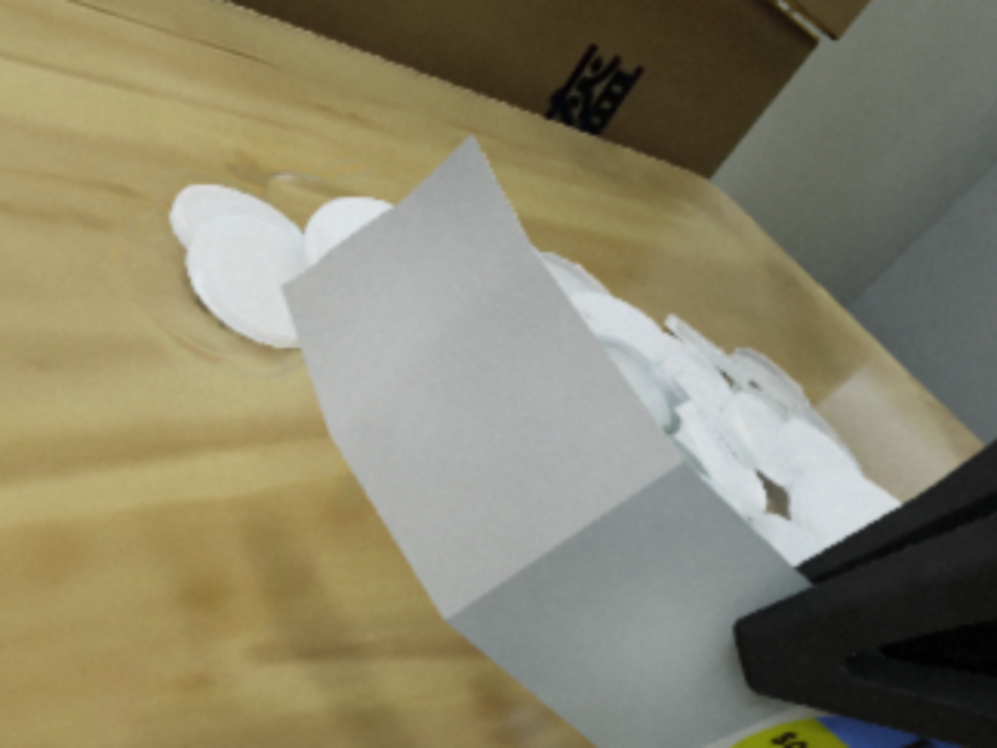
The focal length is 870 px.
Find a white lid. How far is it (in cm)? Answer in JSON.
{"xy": [730, 469], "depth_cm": 33.4}
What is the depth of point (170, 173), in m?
0.332
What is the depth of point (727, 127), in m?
0.902
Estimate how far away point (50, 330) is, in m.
0.241
